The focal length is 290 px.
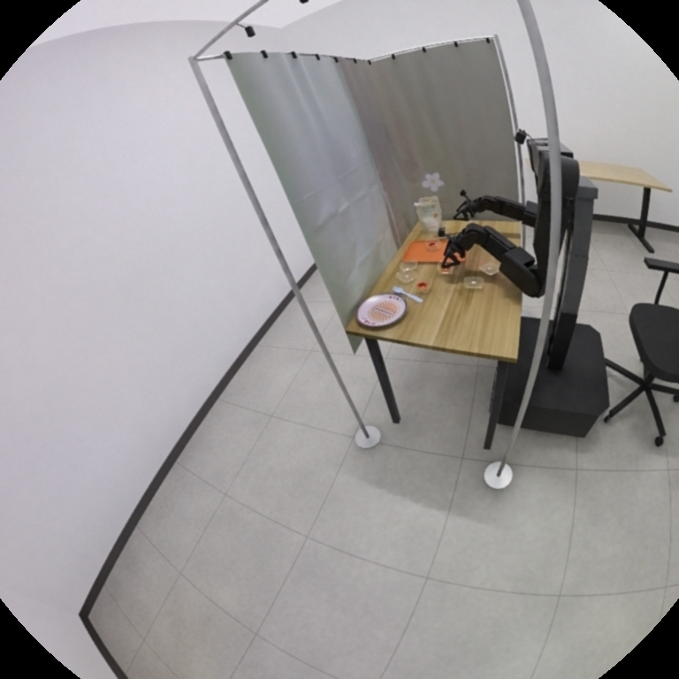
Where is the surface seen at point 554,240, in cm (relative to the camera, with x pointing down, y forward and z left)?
(-17.6, 40.8, -38.5)

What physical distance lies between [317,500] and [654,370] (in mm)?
1700

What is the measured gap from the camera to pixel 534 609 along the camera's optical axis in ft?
2.038

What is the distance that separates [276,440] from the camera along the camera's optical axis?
5.573 ft

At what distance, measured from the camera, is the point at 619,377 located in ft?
3.825

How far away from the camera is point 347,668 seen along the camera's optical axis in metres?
0.658

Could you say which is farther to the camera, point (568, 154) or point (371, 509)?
point (371, 509)

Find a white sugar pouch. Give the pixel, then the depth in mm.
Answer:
(431, 213), 1385 mm

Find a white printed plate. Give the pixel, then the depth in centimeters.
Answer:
(378,307), 109.9 centimeters

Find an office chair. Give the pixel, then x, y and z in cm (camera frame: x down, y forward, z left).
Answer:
(658, 318), at (-10.1, 81.9, -154.9)

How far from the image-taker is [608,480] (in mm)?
851

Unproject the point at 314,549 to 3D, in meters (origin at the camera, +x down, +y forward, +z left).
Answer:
(0.993, 1.144, 0.119)

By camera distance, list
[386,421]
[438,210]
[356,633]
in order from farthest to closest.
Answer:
[386,421] > [438,210] > [356,633]

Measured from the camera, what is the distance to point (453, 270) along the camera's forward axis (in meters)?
1.136

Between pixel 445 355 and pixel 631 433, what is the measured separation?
4.131 ft

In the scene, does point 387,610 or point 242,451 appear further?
point 242,451

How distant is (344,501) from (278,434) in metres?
0.624

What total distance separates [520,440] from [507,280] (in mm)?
803

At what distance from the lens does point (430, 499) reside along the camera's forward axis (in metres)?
1.173

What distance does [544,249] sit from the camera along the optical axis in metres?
0.701
